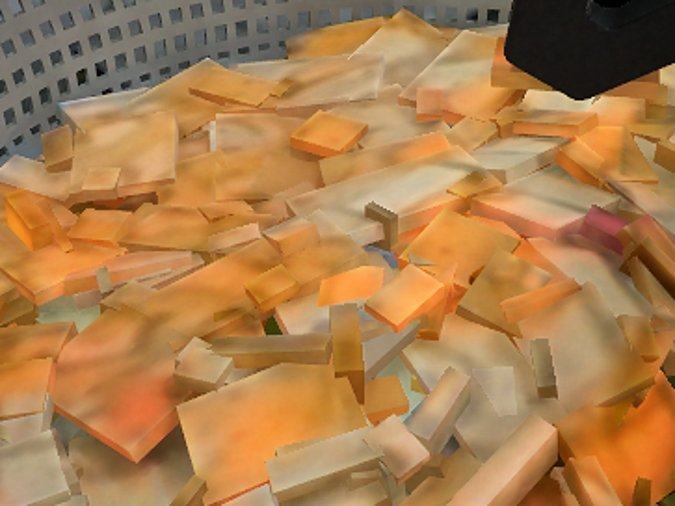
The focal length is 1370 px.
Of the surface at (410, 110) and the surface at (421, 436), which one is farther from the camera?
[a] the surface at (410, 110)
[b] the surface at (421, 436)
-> [a] the surface at (410, 110)
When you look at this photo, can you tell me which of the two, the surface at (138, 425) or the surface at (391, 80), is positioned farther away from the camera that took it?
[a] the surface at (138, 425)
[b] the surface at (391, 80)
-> [b] the surface at (391, 80)
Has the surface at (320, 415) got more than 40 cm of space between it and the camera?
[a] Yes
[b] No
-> [b] No
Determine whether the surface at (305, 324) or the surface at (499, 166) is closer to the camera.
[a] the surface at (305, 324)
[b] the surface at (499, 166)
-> [a] the surface at (305, 324)
